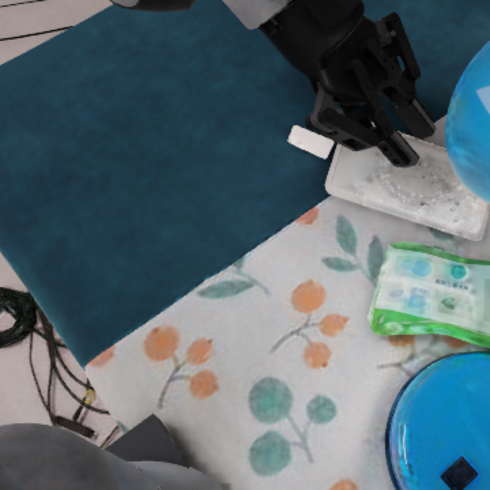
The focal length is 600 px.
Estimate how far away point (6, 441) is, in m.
0.21
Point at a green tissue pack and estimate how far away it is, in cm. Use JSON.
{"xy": [429, 279], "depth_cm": 49.0}
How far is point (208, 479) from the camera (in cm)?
41.9
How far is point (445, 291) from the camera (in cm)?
48.4
